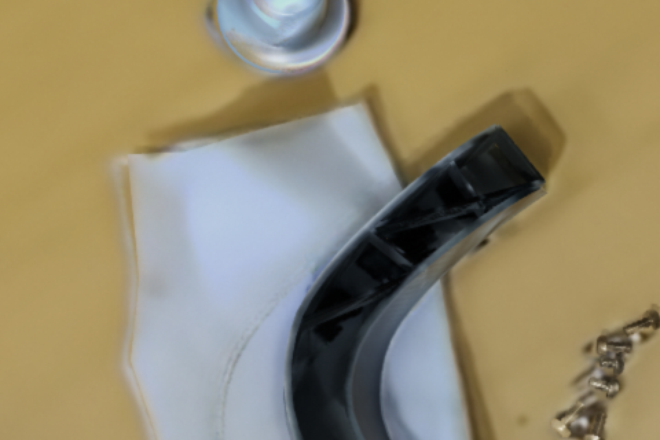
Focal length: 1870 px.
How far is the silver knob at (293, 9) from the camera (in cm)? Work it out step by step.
True size ≈ 3.3 cm
Edges: (217, 1), (343, 15)
Apparent size = √((343 - 217)² + (15 - 1)²) = 127 px
Depth = focal length · true size / apparent size = 1870 · 3.3 / 127 = 48.6 cm
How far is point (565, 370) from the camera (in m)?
0.45
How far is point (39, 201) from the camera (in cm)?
46.8
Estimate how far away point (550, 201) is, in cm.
46.6
